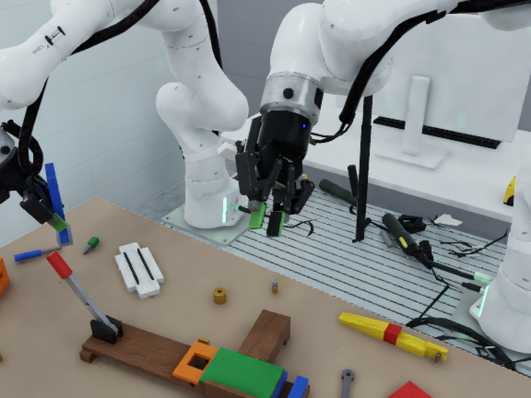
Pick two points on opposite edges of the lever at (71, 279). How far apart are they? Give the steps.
Real size ~ 15.7 cm
Opposite edges: (50, 253), (107, 325)
Apparent size = sqrt((107 - 50)**2 + (325 - 253)**2) = 92 px
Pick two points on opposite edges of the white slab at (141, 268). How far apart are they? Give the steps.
Real size ~ 7.7 cm
Opposite edges: (122, 277), (155, 263)
Apparent size = sqrt((155 - 122)**2 + (277 - 263)**2) = 36 px
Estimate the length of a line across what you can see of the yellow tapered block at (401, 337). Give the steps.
Real size ~ 18.9 cm
Opposite edges: (342, 312), (446, 356)
Apparent size = sqrt((446 - 342)**2 + (356 - 312)**2) = 113 px
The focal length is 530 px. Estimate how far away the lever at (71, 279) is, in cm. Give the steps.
Depth = focal length * real size / apparent size = 530 * 15.7 / 92 = 90.4 cm
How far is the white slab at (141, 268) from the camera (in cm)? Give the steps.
Depth = focal length * real size / apparent size = 530 * 7.7 / 36 = 113.4 cm
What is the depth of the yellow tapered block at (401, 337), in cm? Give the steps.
Depth = focal length * real size / apparent size = 530 * 18.9 / 113 = 88.6 cm
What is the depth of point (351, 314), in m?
0.985
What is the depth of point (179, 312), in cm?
102.6
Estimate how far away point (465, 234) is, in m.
1.442
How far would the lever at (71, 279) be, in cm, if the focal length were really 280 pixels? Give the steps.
Depth = focal length * real size / apparent size = 280 * 15.7 / 92 = 47.8 cm
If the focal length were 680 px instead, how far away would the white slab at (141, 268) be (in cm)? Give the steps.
Depth = focal length * real size / apparent size = 680 * 7.7 / 36 = 145.4 cm
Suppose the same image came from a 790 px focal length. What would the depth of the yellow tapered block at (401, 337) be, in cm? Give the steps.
Depth = focal length * real size / apparent size = 790 * 18.9 / 113 = 132.1 cm
